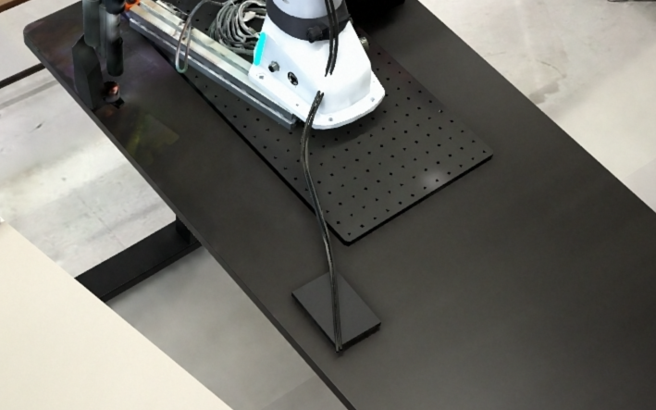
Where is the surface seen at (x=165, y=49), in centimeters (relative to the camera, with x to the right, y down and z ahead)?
(-26.1, -24.9, 230.9)

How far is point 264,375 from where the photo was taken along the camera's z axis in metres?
2.80

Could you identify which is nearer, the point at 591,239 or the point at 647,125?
the point at 591,239

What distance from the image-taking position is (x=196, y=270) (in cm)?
293.4

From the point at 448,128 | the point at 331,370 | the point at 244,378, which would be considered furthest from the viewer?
the point at 244,378

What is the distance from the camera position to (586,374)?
2.04 meters

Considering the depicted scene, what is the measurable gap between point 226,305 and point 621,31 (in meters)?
1.25

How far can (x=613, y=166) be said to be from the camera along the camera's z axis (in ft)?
10.56

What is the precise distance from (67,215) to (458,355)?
1214 millimetres

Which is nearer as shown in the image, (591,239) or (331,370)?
(331,370)

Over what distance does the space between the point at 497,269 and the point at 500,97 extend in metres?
0.34

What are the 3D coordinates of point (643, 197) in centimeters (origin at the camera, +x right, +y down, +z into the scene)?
(68.9, -1.6, 317.1)

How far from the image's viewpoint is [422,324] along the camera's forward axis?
2.06 m

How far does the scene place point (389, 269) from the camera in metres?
2.11

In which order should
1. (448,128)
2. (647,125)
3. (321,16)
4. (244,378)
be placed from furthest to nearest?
(647,125) → (244,378) → (448,128) → (321,16)

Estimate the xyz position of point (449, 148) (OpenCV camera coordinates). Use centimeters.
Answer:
(18.8, -8.8, 224.6)

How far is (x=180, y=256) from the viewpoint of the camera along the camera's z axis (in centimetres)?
291.4

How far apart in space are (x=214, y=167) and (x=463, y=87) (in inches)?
17.43

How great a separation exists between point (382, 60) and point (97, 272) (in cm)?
82.5

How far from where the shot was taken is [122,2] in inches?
82.45

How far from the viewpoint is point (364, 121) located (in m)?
2.26

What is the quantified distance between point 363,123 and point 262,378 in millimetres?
731

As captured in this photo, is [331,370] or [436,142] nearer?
[331,370]
